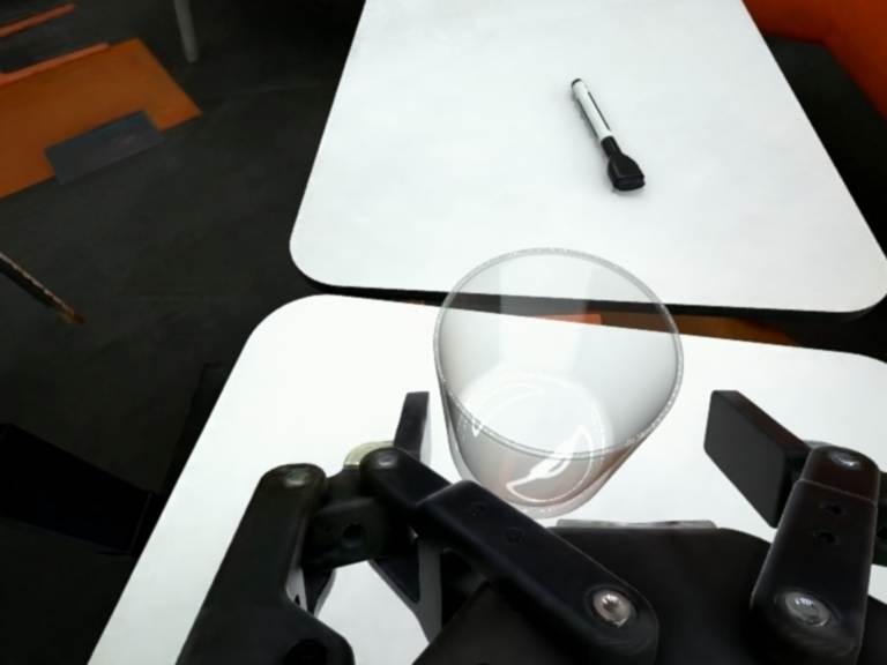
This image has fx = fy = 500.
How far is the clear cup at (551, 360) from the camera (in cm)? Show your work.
Physical span ≈ 10.2 cm
Edge pixels: (455, 467), (631, 273)
Span in pixels = sqrt((631 - 455)^2 + (467 - 273)^2) = 262 px
Distance = focal length * physical span / span in pixels = 500 * 10.2 / 262 = 19.5 cm
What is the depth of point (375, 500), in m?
0.107
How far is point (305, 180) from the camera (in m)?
1.309
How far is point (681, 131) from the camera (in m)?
0.361
